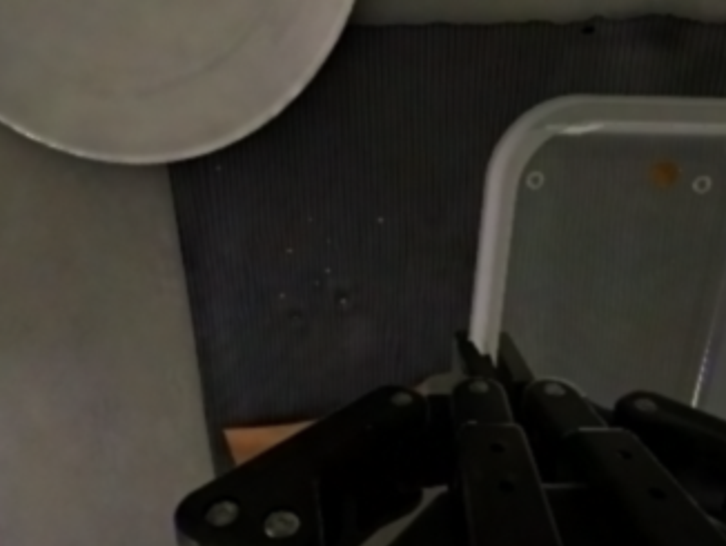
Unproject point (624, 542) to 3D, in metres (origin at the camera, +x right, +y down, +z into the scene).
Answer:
(0.039, 0.041, 0.078)

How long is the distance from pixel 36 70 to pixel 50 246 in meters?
0.082

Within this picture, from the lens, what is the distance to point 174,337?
0.919 feet

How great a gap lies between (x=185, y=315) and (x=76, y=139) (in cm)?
9.5

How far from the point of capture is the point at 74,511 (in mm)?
311

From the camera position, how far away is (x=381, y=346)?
0.908ft

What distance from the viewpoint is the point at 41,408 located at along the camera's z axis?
293 millimetres

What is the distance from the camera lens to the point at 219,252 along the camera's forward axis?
0.265 metres

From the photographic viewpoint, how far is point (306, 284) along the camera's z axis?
0.269m

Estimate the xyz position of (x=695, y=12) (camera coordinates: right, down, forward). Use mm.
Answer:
(142, -110, 236)

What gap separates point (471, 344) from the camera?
0.153 m

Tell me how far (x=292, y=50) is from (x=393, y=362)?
0.502 feet

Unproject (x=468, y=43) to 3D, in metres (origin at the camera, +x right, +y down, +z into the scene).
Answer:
(0.046, -0.097, 0.238)

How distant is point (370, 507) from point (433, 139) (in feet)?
0.578

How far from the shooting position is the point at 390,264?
0.265 metres

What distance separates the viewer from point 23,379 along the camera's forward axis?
0.288 metres
